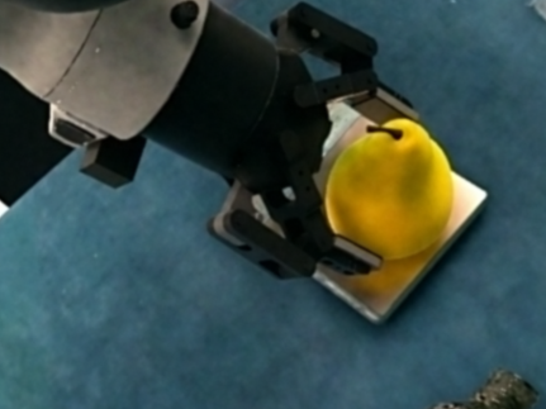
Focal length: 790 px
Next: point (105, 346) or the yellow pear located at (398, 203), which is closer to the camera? the yellow pear located at (398, 203)
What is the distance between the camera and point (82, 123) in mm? 400 millimetres
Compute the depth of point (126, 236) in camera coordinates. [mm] 557 millimetres
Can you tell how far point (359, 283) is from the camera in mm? 490 millimetres
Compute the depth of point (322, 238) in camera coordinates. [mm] 433 millimetres
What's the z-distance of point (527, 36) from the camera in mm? 555 millimetres
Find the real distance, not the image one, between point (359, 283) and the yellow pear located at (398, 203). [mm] 71 millimetres
